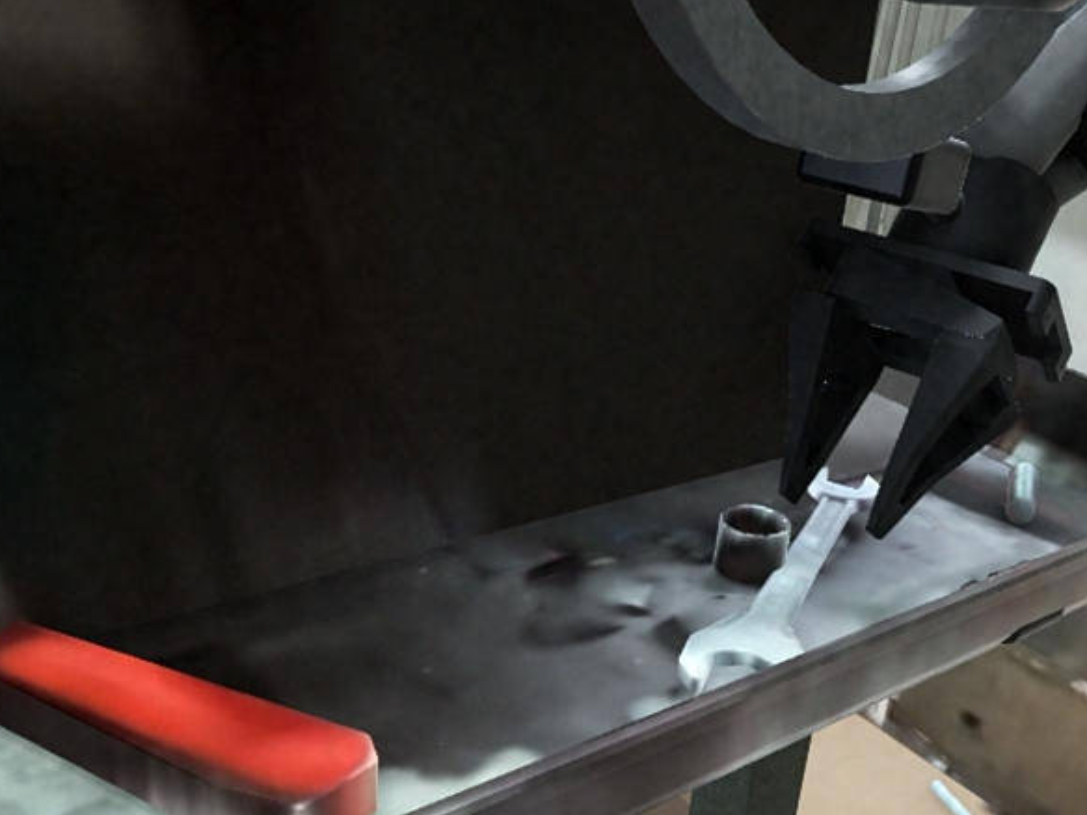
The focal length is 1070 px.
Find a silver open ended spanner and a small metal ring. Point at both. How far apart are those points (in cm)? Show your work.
Silver open ended spanner: pixel (752, 642), depth ≈ 35.0 cm
Small metal ring: pixel (747, 547), depth ≈ 38.9 cm
Difference across the image ≈ 3.1 cm
Depth difference = 38.9 - 35.0 = 3.9 cm
Distance = sqrt(difference across the image^2 + depth difference^2) = sqrt(3.1^2 + 3.9^2) = 5.0 cm
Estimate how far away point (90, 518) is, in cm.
30.6
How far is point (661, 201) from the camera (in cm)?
38.7
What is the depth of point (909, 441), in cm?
38.9
